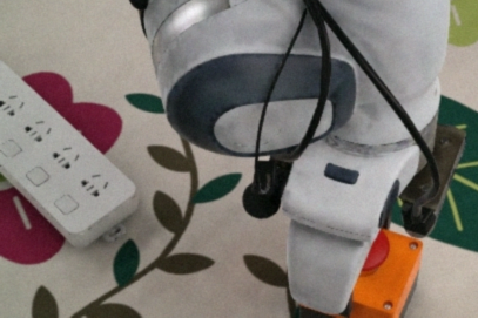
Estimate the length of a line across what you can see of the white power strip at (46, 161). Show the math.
Actual size ≈ 7.4 cm
Opposite edges: (18, 190), (77, 131)
Apparent size = √((77 − 18)² + (190 − 131)²) = 83 px
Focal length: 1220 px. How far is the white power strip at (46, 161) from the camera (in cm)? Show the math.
Distance from the camera = focal length × actual size ÷ apparent size = 1220 × 7.4 ÷ 83 = 108.8 cm
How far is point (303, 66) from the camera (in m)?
0.689
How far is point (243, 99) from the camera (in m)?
0.683
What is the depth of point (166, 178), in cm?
108.8
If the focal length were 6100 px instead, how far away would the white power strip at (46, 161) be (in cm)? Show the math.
Distance from the camera = focal length × actual size ÷ apparent size = 6100 × 7.4 ÷ 83 = 543.9 cm
